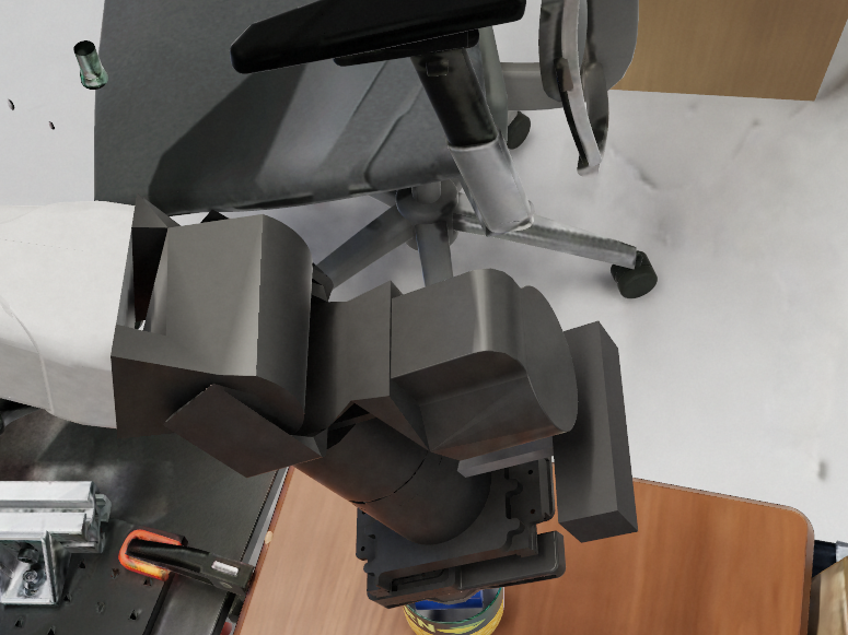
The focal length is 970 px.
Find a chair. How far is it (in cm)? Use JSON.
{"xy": [386, 37], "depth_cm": 81.8}
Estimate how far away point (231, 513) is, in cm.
70.5
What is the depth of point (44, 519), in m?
0.656
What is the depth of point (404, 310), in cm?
35.5
